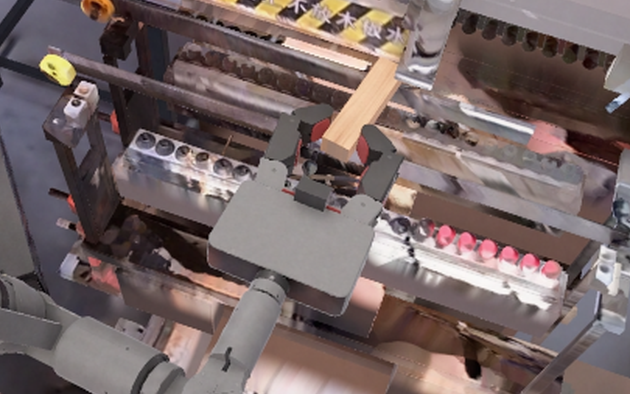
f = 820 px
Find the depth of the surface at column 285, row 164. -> 105.0 cm
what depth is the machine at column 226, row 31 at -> 123.5 cm
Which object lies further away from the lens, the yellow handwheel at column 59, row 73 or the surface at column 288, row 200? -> The yellow handwheel at column 59, row 73
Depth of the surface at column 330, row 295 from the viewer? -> 92.0 cm
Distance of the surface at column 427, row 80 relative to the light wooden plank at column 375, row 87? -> 7.7 cm
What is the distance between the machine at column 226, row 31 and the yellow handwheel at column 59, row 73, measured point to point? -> 25.4 cm
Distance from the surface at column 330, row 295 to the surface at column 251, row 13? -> 49.1 cm
